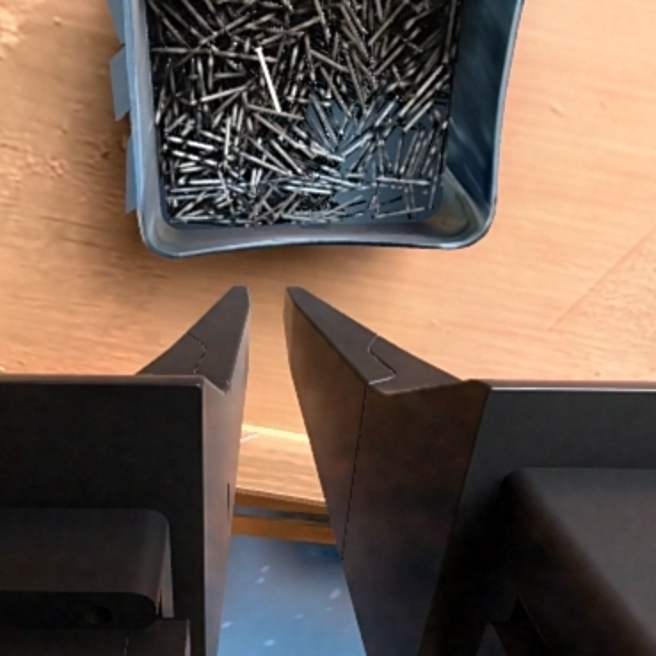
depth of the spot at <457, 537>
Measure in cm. The spot at <457, 537> sits about 5.2 centimetres away.
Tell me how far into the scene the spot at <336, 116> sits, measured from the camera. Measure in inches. Roughly 5.1 inches.
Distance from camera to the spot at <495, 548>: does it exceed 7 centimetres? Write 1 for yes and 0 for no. 0
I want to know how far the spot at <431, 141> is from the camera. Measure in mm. About 141 millimetres.
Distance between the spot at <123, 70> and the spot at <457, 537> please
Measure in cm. Around 11.3 centimetres, point to point.
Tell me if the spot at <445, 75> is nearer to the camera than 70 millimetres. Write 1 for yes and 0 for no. 0
